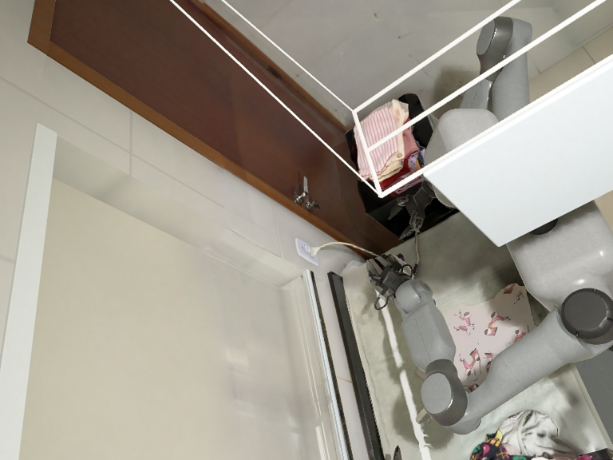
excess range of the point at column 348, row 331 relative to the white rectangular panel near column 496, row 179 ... 1.2 meters
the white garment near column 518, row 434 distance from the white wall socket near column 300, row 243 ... 0.9 meters
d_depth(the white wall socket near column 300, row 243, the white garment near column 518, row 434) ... 0.5 meters
